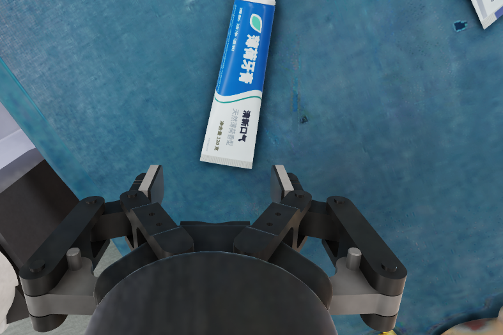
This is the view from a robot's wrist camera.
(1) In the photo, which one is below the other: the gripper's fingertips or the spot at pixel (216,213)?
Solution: the spot at pixel (216,213)
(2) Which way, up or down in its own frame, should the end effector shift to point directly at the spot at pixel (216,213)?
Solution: down
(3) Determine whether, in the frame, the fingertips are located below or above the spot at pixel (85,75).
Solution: below
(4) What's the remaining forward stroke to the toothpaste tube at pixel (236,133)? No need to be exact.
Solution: 15 cm
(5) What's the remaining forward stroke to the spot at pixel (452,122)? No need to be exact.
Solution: 16 cm
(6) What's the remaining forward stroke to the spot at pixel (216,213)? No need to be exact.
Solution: 16 cm
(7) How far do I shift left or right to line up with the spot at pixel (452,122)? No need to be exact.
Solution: right: 25 cm
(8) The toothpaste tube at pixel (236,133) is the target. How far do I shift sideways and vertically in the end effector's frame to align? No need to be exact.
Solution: right: 2 cm / down: 2 cm
